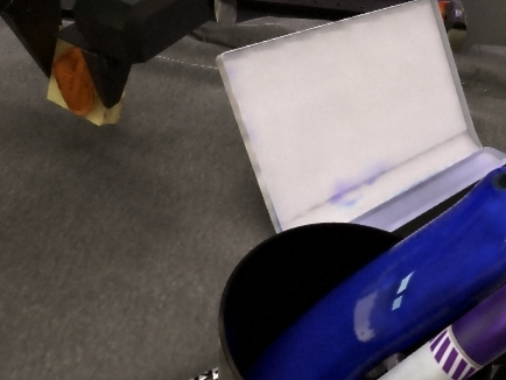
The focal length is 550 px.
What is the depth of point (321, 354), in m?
0.186
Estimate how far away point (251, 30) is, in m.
0.505
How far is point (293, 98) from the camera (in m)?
0.341
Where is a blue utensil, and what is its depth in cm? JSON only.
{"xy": [472, 233], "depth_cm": 17.0}
